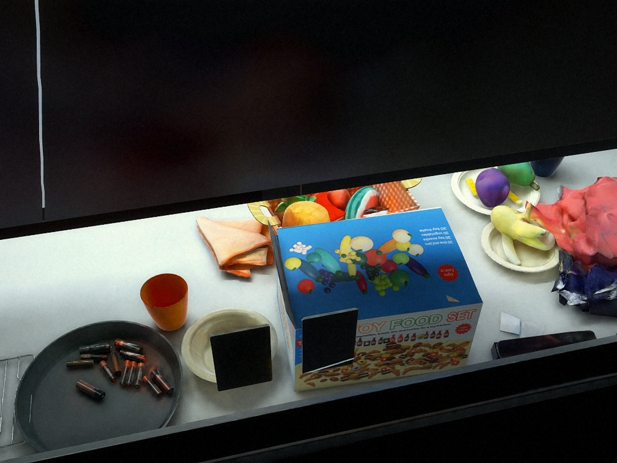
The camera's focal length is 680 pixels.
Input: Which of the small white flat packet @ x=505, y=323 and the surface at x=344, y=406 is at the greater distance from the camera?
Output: Probably the small white flat packet @ x=505, y=323.
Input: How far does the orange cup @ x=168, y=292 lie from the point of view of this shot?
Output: Approximately 1174 mm.
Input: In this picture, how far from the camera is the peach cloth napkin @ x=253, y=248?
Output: 1262 mm or so.
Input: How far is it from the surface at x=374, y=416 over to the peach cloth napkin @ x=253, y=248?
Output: About 402 mm, straight-line.
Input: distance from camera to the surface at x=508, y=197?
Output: The surface at x=508, y=197 sits about 1409 mm away.
